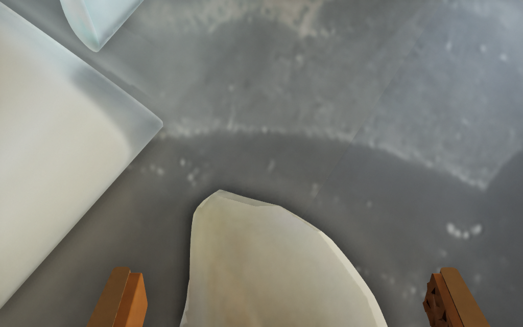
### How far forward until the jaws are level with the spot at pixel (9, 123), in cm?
1.6

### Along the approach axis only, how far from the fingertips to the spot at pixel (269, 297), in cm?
1.2

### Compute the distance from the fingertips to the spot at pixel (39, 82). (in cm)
8.0

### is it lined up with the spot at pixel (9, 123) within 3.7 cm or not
No.

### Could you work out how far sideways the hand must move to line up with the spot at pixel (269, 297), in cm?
left: 0.3

